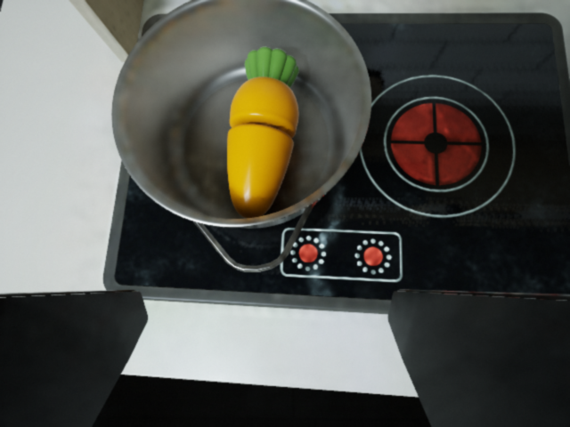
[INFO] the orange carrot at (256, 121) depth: 161 mm
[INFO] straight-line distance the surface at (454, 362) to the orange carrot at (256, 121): 135 mm
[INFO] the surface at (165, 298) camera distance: 181 mm
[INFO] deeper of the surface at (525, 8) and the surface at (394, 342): The surface at (525, 8)
